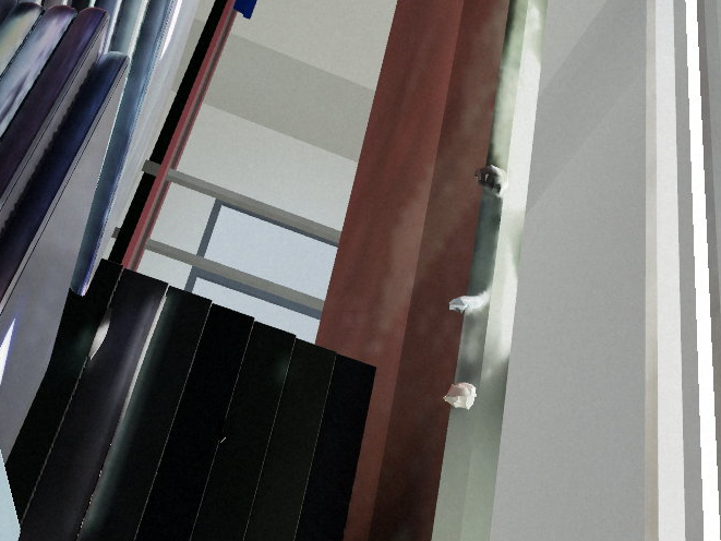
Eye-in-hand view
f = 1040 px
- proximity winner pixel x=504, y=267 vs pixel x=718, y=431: Pixel x=504, y=267
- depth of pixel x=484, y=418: 781 mm
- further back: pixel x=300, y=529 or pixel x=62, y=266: Pixel x=300, y=529
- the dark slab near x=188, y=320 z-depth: 717 mm
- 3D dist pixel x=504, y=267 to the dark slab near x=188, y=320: 288 mm
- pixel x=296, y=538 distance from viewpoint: 673 mm
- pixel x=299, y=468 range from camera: 696 mm
